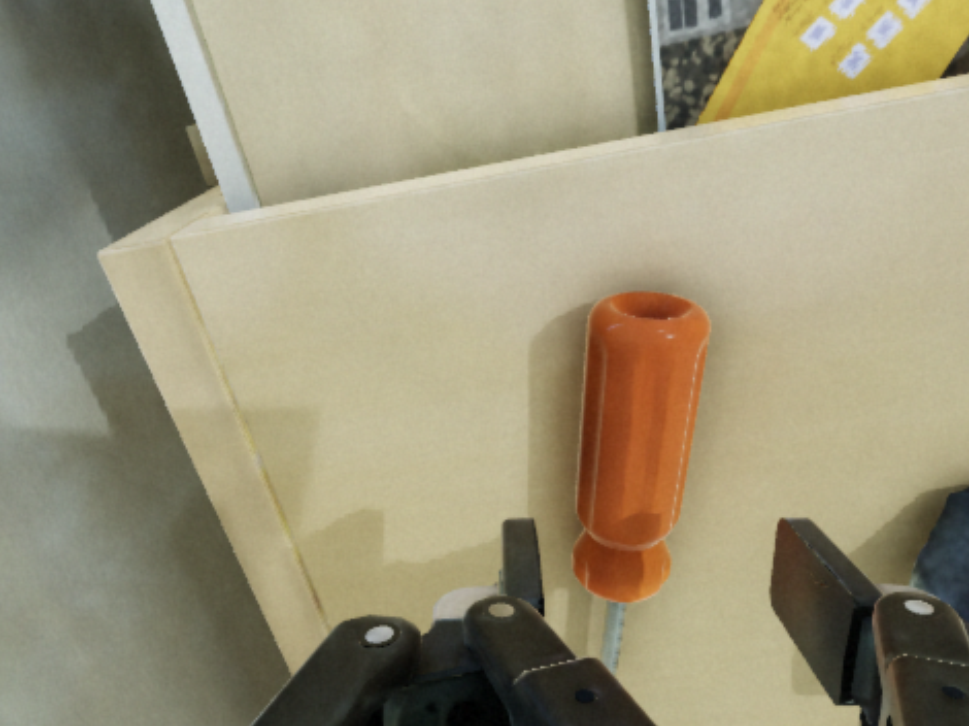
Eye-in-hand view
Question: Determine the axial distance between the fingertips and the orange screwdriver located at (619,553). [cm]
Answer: 3.9 cm

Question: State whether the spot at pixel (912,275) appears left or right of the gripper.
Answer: right

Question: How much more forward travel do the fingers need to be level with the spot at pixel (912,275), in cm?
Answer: 4.8 cm

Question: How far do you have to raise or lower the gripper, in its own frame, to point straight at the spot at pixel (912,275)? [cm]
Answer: up by 5.6 cm

